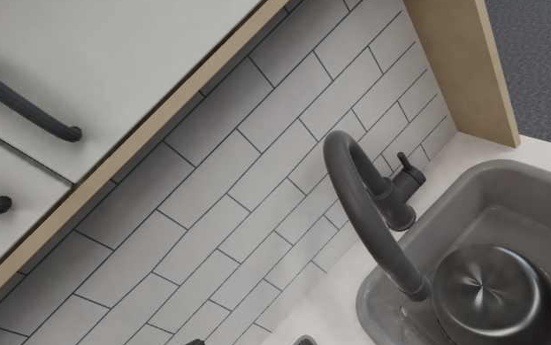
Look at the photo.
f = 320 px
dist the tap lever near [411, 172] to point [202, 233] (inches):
9.2
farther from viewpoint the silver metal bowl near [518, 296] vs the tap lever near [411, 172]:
tap lever
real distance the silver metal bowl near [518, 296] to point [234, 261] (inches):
10.6
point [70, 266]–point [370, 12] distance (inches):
13.6
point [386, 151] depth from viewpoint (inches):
14.7
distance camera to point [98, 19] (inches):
6.7
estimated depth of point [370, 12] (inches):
11.8
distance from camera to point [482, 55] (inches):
11.2
